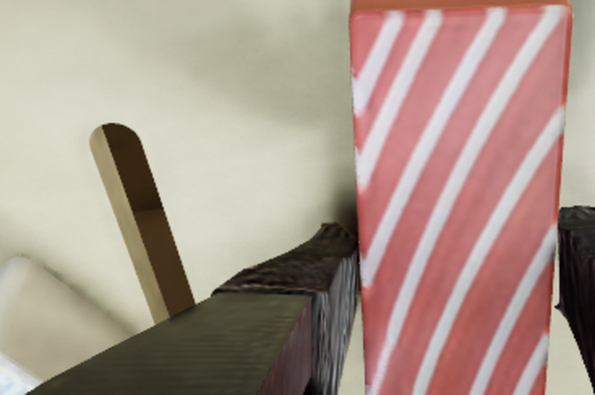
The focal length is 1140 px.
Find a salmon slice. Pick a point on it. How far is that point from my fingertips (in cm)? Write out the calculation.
Where the fingertips would meet: pixel (453, 237), depth ≈ 15.3 cm
Salmon slice: pixel (454, 93), depth ≈ 12.8 cm
Ahead = object depth - fingertip depth = 12.8 - 15.3 = -2.5 cm
Right of the fingertips ≈ -0.1 cm
Down from the fingertips ≈ -1.7 cm
Total distance = sqrt(ahead^2 + right^2 + down^2) = sqrt((-2.5)^2 + (-0.1)^2 + (-1.7)^2) = 3.0 cm
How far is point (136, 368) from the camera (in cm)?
10.0
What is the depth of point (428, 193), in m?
0.135
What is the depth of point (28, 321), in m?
0.168
